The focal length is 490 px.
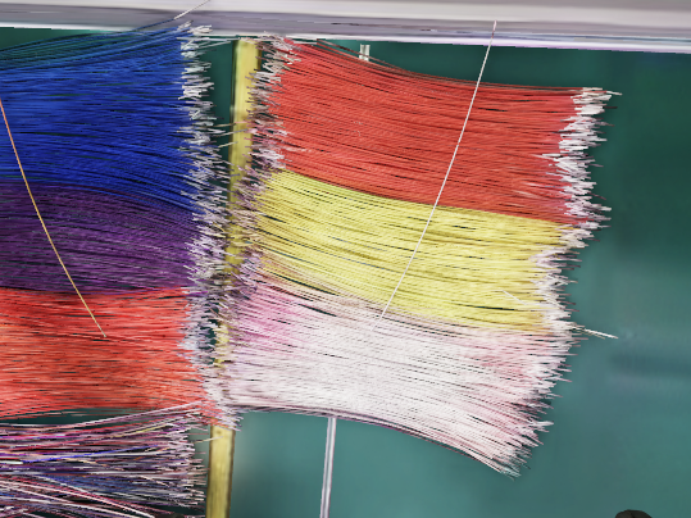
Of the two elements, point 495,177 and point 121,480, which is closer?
point 495,177

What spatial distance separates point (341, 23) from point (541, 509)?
1.318 ft

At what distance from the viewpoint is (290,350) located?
0.376 meters

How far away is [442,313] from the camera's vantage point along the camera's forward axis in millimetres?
357

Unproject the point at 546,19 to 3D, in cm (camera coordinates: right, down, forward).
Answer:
(14.9, -17.5, 36.3)

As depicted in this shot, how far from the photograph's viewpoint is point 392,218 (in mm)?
368

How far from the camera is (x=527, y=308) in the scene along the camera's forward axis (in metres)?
0.349

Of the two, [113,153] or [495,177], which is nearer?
[495,177]

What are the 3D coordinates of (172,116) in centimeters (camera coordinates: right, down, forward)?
(-12.6, -10.4, 39.1)

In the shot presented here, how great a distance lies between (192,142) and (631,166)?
325 mm

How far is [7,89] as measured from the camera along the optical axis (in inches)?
16.02

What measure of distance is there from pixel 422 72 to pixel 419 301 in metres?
0.171

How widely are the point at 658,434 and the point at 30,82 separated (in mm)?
541

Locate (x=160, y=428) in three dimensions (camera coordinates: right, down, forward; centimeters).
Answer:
(-14.3, 13.4, 39.2)

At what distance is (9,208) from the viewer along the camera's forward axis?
15.89 inches

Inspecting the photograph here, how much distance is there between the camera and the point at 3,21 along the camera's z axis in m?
0.422

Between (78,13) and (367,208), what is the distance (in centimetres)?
26.3

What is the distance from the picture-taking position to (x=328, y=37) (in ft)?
1.266

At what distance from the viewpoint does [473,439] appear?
1.160ft

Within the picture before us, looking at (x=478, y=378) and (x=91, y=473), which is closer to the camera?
(x=478, y=378)

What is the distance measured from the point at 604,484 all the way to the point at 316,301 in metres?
0.263
